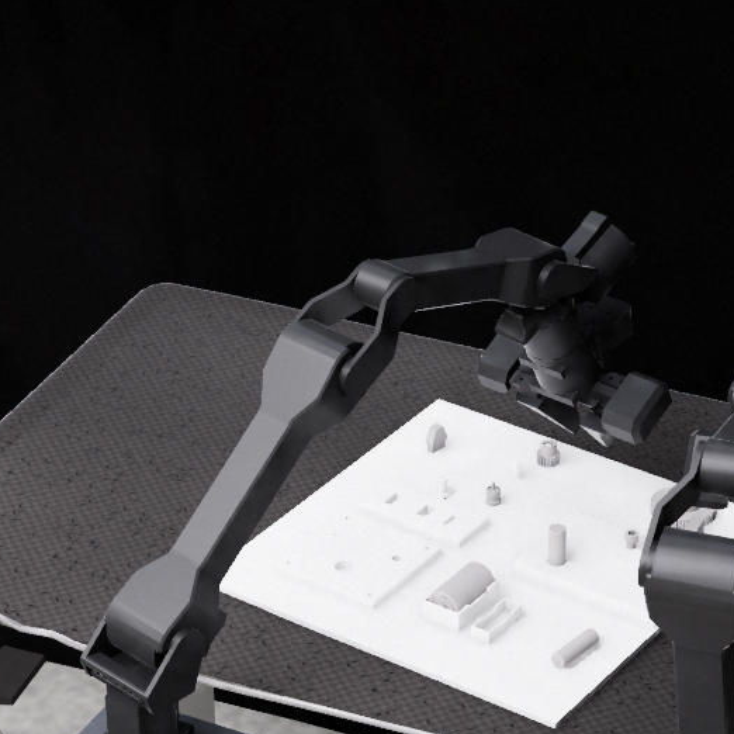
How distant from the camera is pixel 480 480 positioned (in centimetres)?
297.9

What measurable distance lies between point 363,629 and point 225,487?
0.257 m

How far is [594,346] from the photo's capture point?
2.865 meters

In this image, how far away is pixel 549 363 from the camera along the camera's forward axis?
2831 mm

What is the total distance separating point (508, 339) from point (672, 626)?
0.758 m

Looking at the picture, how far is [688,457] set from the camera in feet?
8.394

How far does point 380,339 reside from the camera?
8.498 feet

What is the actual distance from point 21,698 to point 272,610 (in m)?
1.289

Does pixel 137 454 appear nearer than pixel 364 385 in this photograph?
No

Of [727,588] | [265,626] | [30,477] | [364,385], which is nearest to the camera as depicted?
[727,588]

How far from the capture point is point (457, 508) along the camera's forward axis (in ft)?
9.587

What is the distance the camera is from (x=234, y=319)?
3262 mm

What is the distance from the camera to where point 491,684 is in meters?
2.698

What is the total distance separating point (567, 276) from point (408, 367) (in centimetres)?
44.1

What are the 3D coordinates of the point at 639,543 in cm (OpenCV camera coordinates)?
(24.9, 16.2, 285.8)

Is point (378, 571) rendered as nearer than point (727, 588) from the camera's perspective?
No

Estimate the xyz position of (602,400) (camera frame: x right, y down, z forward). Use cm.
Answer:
(21.7, 3.0, 287.6)
